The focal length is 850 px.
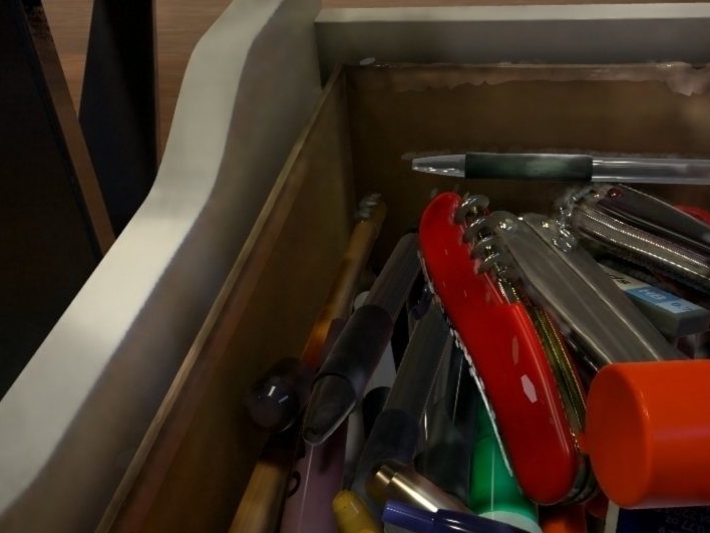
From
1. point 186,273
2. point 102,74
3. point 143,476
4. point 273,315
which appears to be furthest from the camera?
point 102,74

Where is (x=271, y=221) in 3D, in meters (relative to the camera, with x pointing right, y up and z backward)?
(-0.020, 0.011, -0.208)

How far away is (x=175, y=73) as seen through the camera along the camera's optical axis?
1.381m

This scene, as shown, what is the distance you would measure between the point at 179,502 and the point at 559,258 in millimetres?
129

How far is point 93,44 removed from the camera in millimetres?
1100

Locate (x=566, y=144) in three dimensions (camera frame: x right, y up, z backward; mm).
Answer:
(68, 39, -275)

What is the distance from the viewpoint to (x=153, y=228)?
19.4cm

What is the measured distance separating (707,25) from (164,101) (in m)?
1.128

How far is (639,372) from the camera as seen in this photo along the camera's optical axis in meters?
0.157

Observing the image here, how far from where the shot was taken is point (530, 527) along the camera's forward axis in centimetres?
19.4

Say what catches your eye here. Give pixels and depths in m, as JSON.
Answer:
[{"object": "multitool", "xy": [647, 222], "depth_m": 0.239}, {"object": "clear pen", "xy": [554, 165], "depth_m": 0.264}, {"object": "red pocket knife", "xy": [541, 403], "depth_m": 0.200}]

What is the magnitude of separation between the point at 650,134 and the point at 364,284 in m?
0.103

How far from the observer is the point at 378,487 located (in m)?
0.186

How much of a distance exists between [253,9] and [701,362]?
0.157 metres

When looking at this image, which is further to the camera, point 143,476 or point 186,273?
point 186,273

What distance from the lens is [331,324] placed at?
0.755 feet

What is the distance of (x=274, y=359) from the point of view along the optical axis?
0.218 metres

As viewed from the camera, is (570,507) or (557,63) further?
(557,63)
